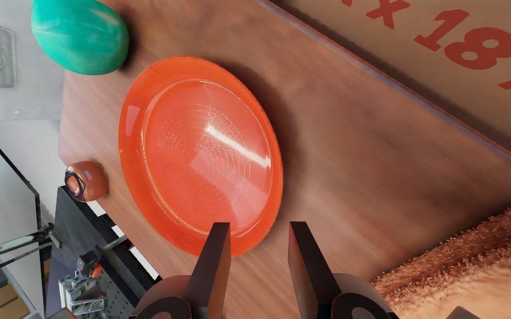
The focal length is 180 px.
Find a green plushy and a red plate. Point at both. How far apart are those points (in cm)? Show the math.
Green plushy: pixel (69, 22), depth: about 14.2 cm
Red plate: pixel (169, 159), depth: about 19.2 cm
Offset across the image: about 12.3 cm
Depth offset = 19.2 - 14.2 = 5.0 cm
Straight-line distance = sqrt(offset across the image^2 + depth offset^2) = sqrt(12.3^2 + 5.0^2) = 13.3 cm
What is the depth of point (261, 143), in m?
0.146
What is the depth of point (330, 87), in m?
0.120
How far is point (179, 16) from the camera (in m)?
0.154
